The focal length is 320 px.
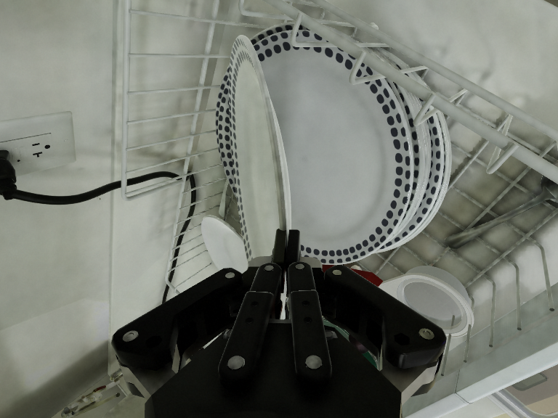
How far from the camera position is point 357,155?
0.325 m

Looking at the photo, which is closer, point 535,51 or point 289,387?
point 289,387

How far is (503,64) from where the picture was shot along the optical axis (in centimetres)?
27.8

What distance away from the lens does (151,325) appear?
128 millimetres

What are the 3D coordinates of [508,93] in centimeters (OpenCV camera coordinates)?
(21.5, -10.8, 28.4)

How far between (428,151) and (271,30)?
0.653 ft

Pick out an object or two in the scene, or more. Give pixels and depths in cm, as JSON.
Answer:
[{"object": "steel spoon", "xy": [548, 189], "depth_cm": 28.1}, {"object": "white patterned plate", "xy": [273, 213], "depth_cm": 29.8}]

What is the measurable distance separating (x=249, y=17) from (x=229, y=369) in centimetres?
43.9

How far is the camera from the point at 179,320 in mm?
134

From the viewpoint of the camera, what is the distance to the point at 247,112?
13.86 inches

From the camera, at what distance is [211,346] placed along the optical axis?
0.122m

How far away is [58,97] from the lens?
0.363 m

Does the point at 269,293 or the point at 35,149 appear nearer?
the point at 269,293

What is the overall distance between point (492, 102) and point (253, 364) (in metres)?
0.232

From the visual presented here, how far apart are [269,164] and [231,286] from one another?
0.516ft

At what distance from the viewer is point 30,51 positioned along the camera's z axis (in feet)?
1.039

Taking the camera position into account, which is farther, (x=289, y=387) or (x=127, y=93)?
(x=127, y=93)

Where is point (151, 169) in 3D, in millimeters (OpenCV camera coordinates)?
(-207, -65, 536)
